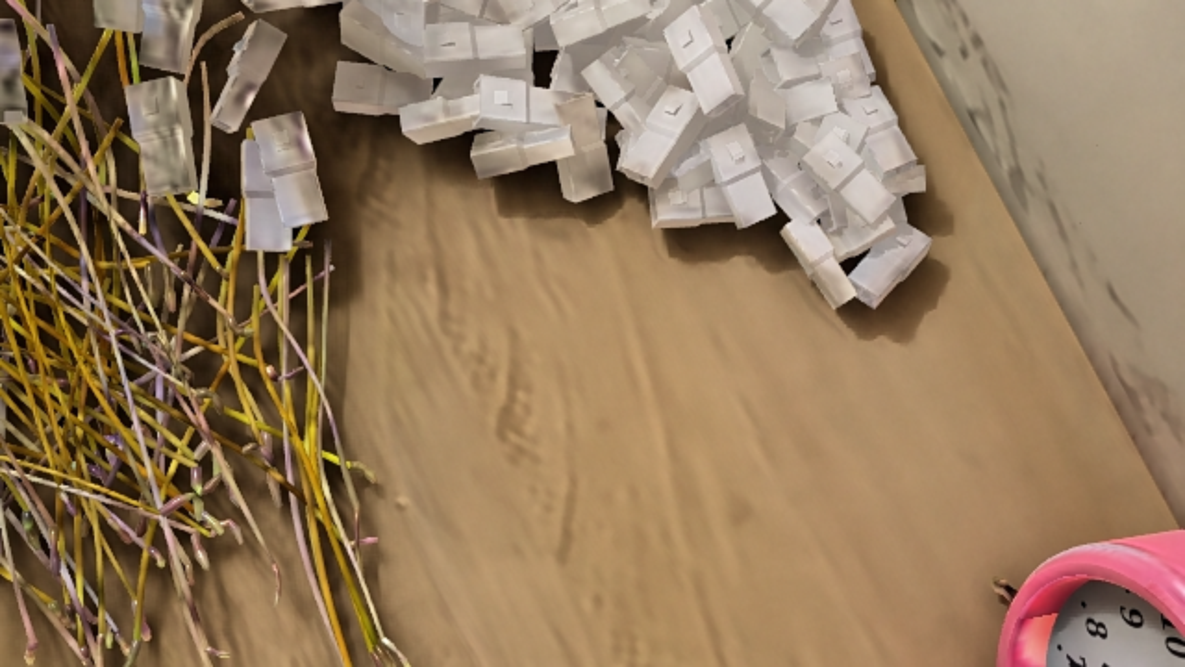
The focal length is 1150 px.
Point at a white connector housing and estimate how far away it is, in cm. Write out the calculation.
Pixel: (502, 158)
Edges: (470, 158), (571, 136)
Size in pixels = sqrt((571 - 470)^2 + (158 - 136)^2) = 103 px
Actual size: about 2.9 cm
Distance from the camera = focal length * actual size / size in pixels = 1150 * 2.9 / 103 = 32.4 cm
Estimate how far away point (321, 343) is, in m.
0.31
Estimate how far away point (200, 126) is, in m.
0.32
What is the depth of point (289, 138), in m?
0.30
